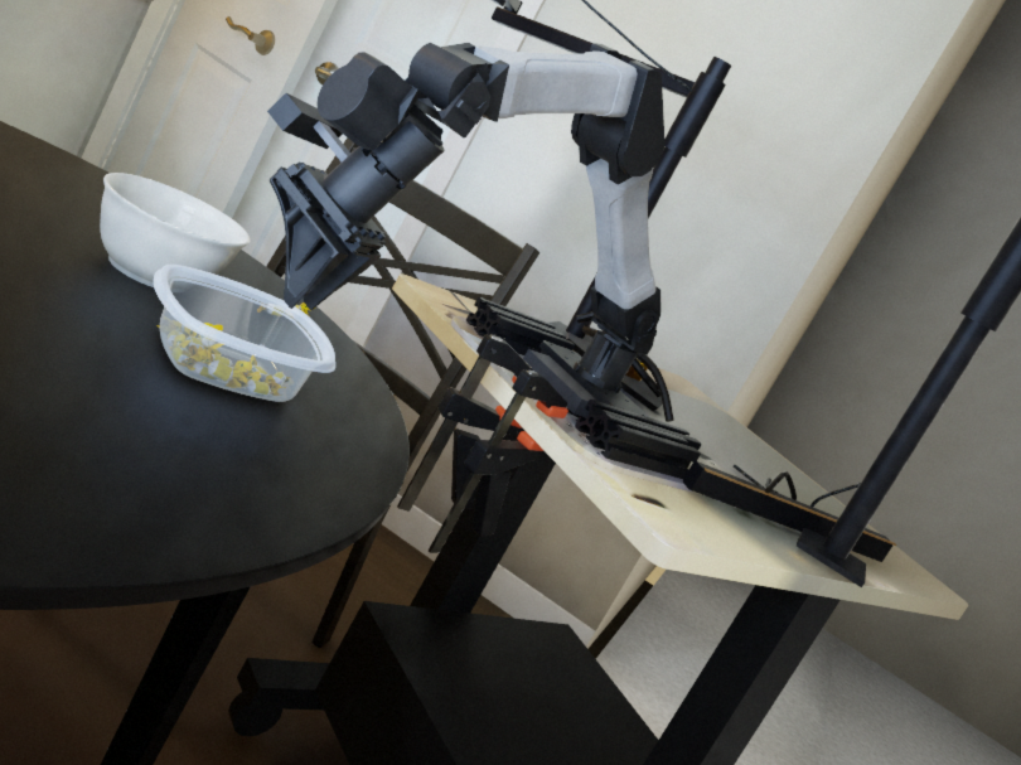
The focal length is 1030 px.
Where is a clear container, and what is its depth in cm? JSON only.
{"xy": [261, 334], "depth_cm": 107.8}
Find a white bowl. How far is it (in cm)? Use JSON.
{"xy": [146, 233], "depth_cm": 106.2}
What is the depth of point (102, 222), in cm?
108.9
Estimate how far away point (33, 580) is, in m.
0.585
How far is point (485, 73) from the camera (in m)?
0.950
